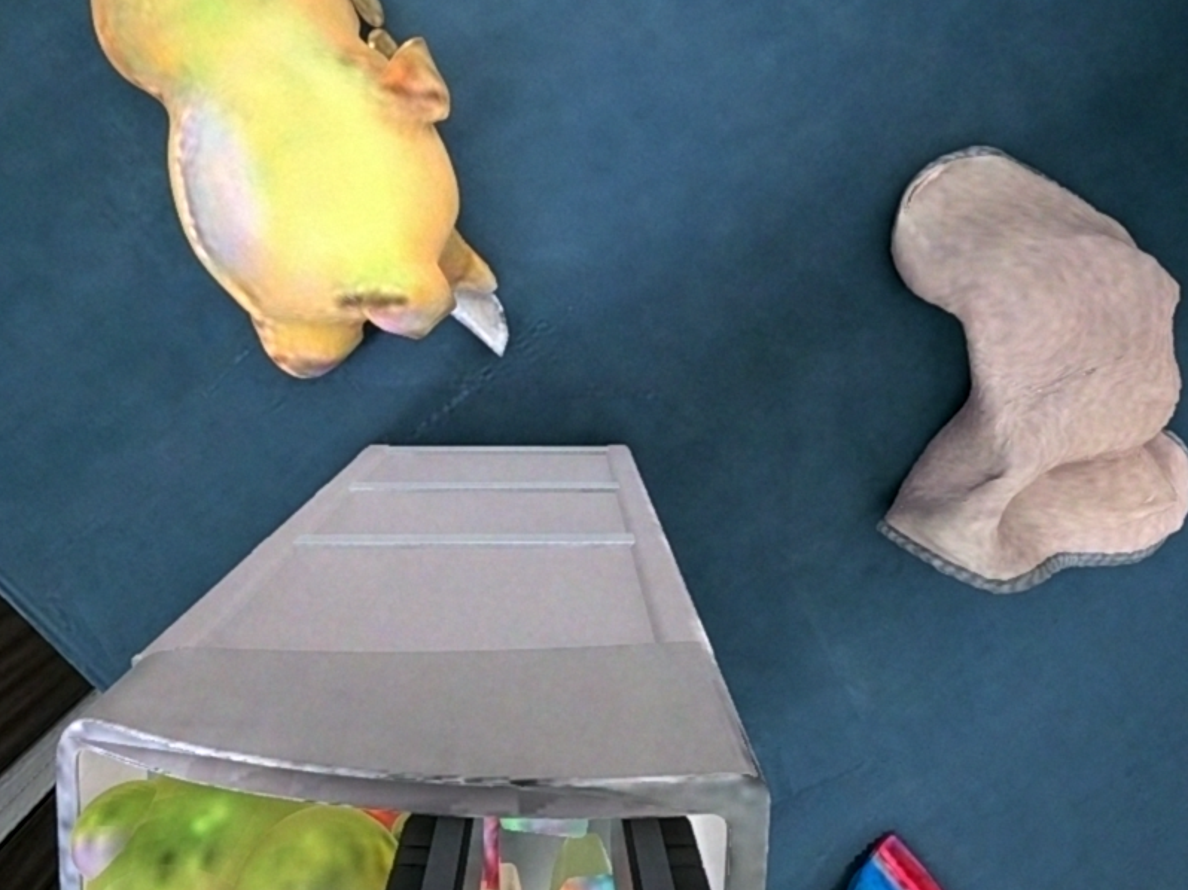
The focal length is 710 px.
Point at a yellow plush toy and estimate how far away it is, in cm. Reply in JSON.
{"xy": [308, 240], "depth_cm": 27.5}
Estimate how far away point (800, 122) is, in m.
0.348
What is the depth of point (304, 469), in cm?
36.7
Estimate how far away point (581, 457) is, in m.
0.351
